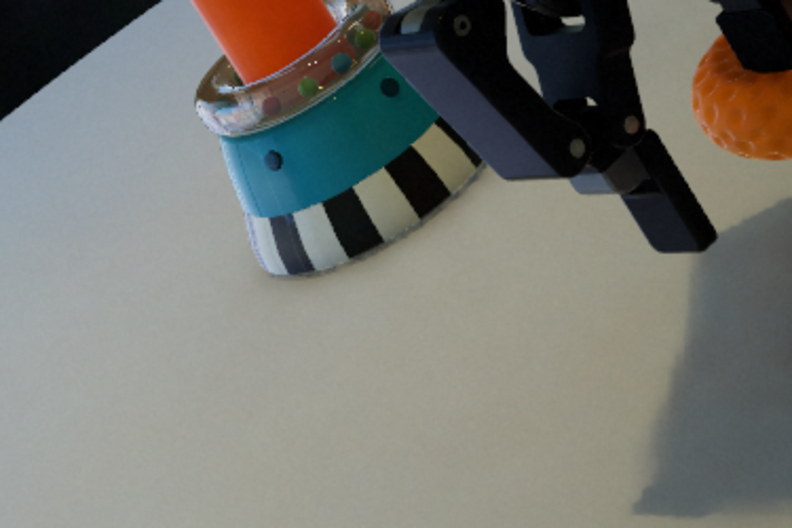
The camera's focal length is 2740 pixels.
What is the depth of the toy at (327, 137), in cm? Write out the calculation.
Real size ≈ 3.3 cm
Opposite edges: (311, 105), (353, 185)
Size in pixels = √((353 − 311)² + (185 − 105)²) = 90 px
Depth = focal length × real size / size in pixels = 2740 × 3.3 / 90 = 100.5 cm
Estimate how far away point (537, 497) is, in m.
0.78
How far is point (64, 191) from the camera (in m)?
1.28
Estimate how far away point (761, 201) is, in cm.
85.3
